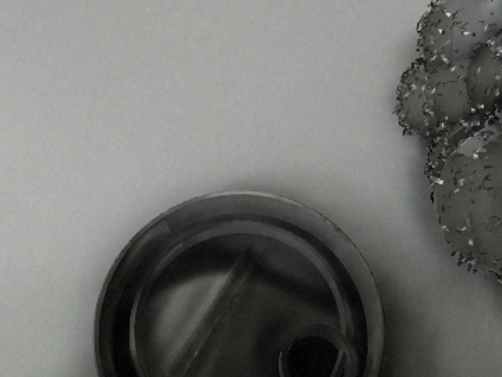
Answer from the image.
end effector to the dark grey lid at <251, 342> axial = 2 cm
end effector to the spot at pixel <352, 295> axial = 3 cm
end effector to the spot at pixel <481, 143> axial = 4 cm
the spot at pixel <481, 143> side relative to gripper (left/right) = right
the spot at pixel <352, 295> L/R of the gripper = right
